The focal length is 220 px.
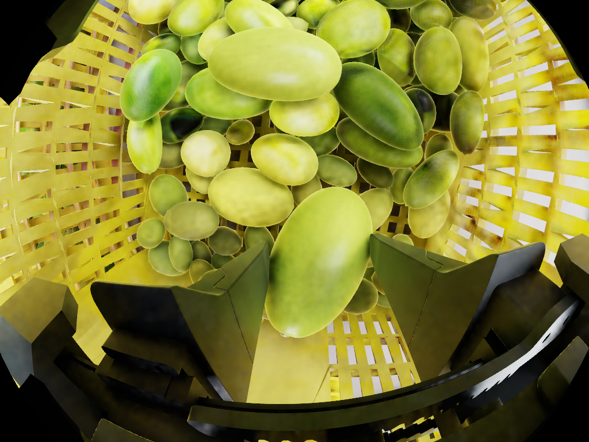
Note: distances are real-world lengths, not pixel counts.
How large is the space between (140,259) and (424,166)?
28.8 cm

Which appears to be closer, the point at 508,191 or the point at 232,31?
the point at 232,31

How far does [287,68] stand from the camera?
0.288 feet

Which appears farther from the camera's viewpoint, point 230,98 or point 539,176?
point 539,176

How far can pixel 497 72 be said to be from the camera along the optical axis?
0.324ft

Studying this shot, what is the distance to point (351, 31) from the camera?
0.11m

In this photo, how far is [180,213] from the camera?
177mm

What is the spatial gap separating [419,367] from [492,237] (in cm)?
13.2

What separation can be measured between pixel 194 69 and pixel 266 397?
27.1cm

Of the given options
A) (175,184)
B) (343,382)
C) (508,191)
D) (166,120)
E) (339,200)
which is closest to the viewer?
(339,200)

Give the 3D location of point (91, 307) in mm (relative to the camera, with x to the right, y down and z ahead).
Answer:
(-176, 75, 125)

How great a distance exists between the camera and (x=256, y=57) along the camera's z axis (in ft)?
0.28

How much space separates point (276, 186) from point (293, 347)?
0.440ft

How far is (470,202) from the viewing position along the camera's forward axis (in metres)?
0.23

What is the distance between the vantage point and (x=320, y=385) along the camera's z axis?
0.13 metres

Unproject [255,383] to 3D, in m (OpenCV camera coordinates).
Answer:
(-0.027, 0.112, 0.124)

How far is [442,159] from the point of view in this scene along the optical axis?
0.14 metres
